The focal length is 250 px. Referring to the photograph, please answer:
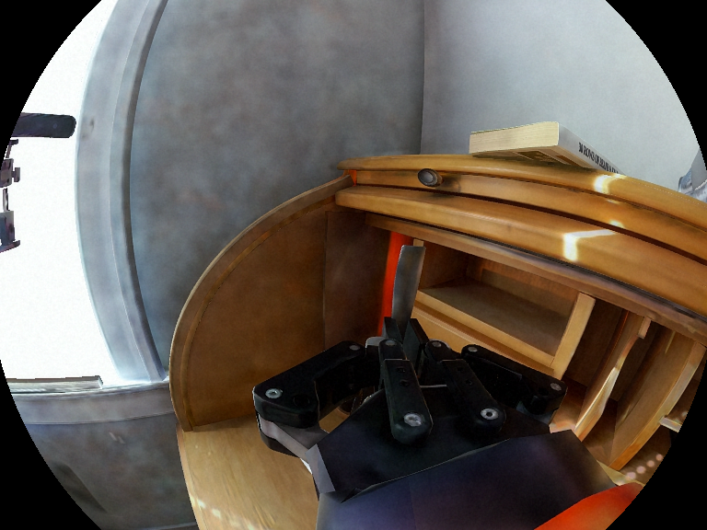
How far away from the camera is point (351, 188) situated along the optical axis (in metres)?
0.341

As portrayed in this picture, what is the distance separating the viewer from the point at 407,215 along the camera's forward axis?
243mm

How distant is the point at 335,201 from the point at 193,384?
1.136 ft

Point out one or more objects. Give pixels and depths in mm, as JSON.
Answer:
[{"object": "silver utensil", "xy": [402, 291], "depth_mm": 148}, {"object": "book", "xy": [551, 143], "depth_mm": 110}]

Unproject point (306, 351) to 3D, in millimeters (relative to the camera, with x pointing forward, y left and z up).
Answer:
(399, 79, -145)

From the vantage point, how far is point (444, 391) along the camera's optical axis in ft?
0.274

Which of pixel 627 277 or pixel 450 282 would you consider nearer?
pixel 627 277

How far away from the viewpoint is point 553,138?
10.8cm

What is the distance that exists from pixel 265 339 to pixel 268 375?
74mm

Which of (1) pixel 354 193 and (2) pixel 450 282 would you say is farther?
(2) pixel 450 282

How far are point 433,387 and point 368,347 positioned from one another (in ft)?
0.145

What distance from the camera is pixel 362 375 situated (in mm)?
112

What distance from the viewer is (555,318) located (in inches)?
9.99

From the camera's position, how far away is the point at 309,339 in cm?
39.6

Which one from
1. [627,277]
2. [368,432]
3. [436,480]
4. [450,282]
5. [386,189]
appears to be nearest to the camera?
[436,480]

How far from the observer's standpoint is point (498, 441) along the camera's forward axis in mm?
55

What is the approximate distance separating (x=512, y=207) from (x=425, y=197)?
8.8cm

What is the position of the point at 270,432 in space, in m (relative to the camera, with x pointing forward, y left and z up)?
(0.071, 0.029, -0.058)
